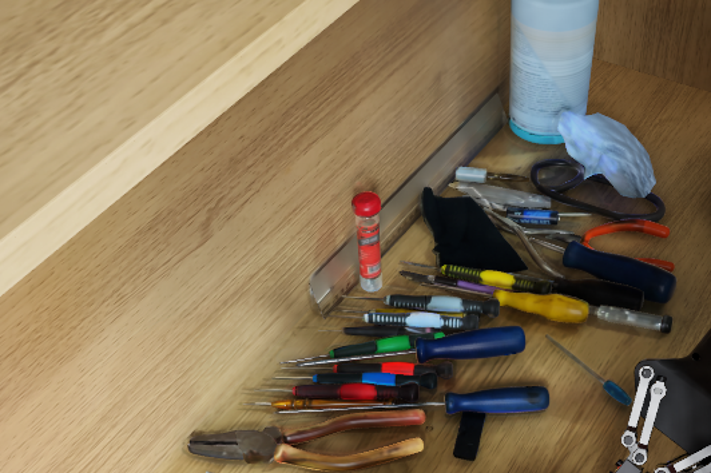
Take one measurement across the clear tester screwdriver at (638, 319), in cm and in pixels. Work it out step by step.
True size ≈ 7.0 cm
Opposite edges: (589, 311), (672, 325)
Apparent size = sqrt((672 - 589)^2 + (325 - 311)^2) = 84 px
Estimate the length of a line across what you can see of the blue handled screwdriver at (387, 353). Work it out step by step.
True size ≈ 18.6 cm
Opposite edges: (295, 364), (525, 338)
Apparent size = sqrt((525 - 295)^2 + (364 - 338)^2) = 231 px
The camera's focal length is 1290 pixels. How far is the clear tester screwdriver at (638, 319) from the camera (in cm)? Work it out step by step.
Distance from the camera = focal length * true size / apparent size = 1290 * 7.0 / 84 = 107.5 cm
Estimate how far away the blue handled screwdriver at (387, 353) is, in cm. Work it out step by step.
Distance from the camera = focal length * true size / apparent size = 1290 * 18.6 / 231 = 103.9 cm
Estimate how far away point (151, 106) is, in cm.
38.8
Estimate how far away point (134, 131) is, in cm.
37.9
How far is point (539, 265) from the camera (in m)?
1.126
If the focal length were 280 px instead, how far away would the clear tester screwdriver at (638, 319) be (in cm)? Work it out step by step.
Distance from the camera = focal length * true size / apparent size = 280 * 7.0 / 84 = 23.3 cm
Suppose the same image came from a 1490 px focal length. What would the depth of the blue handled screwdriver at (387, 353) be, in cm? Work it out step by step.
Distance from the camera = focal length * true size / apparent size = 1490 * 18.6 / 231 = 120.0 cm
